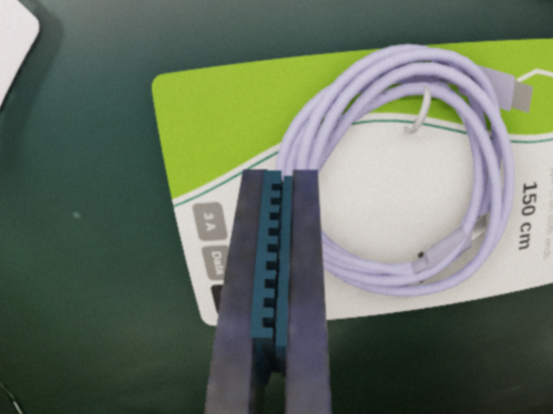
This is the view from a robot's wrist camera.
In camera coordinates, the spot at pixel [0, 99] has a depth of 5.6 inches.
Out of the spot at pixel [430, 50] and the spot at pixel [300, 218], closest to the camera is the spot at pixel [300, 218].
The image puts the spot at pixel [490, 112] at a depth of 4.7 inches.
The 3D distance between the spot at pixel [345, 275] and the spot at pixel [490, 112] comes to 2.9 inches.
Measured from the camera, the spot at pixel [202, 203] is 5.9 inches away.
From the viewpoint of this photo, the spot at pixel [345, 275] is 5.9 inches away.
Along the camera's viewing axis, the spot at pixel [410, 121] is 5.2 inches out.
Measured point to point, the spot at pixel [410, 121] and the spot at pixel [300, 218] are 2.6 inches apart.
